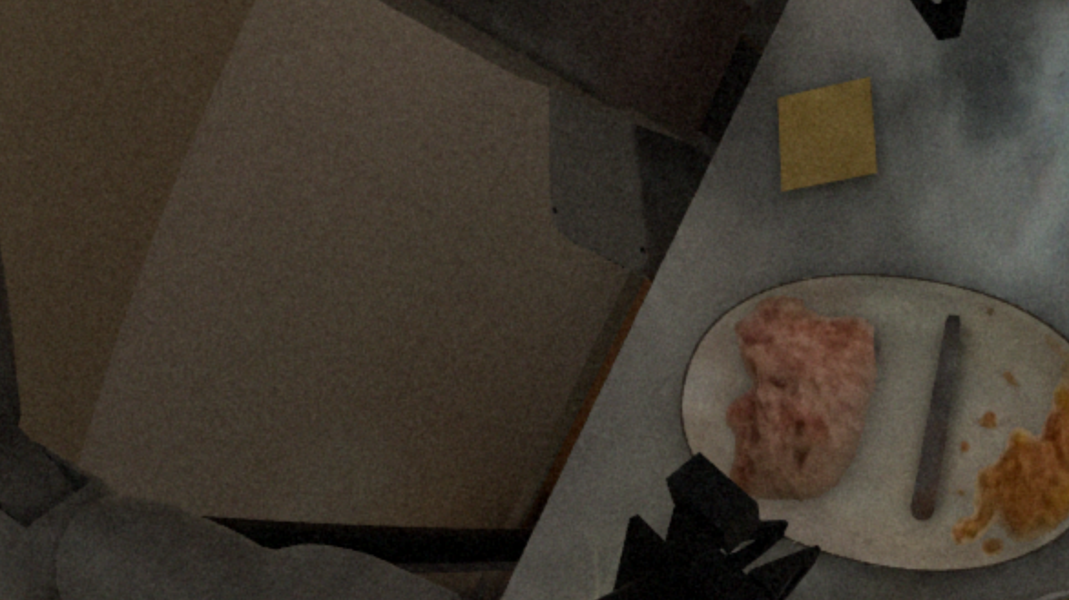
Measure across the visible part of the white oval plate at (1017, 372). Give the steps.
Real size ≈ 19.7 cm
Edge pixels: (868, 564), (925, 279)
Apparent size = √((925 − 868)² + (564 − 279)²) = 291 px
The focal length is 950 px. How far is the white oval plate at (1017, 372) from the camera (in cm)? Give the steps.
Distance = focal length × real size ÷ apparent size = 950 × 19.7 ÷ 291 = 64.3 cm
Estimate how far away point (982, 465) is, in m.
0.601
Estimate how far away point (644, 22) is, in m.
0.878
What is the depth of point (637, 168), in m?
1.261
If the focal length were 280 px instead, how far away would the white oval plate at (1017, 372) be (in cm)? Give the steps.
Distance = focal length × real size ÷ apparent size = 280 × 19.7 ÷ 291 = 19.0 cm
